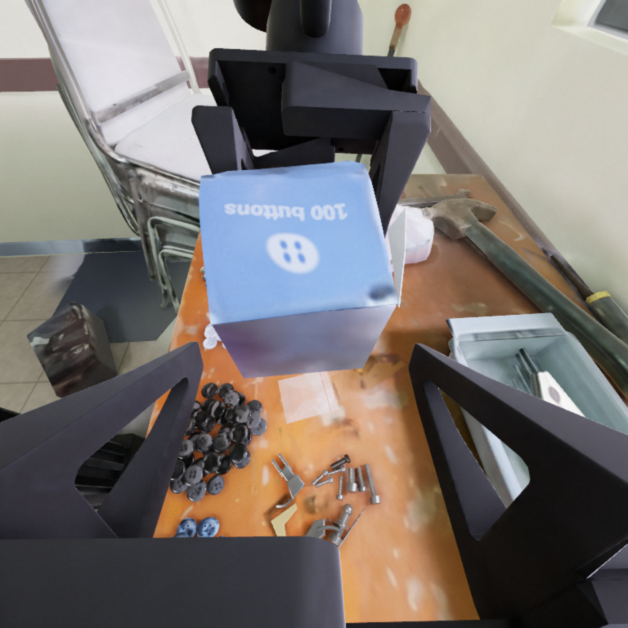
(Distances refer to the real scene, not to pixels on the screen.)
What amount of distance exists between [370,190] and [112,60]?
0.91m

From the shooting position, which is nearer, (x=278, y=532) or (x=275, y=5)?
(x=275, y=5)

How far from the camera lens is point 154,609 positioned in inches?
1.17

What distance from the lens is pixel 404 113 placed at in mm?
126

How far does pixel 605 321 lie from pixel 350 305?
38.7cm

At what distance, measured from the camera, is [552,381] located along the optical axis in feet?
0.75

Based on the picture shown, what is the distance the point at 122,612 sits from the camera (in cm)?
3.0

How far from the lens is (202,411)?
249 millimetres

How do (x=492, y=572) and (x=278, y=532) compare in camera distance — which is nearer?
(x=492, y=572)

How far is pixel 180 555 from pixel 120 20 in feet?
3.44

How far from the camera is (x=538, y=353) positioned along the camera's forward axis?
0.930ft

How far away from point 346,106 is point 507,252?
1.053 feet

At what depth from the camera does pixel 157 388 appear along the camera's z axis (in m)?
0.08

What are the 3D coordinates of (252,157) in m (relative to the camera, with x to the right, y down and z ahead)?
(-0.038, -0.096, 0.167)

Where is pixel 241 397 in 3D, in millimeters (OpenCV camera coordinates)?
(-69, 80, 260)

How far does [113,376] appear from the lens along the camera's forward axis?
1.07 metres

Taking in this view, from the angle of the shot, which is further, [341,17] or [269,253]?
[341,17]
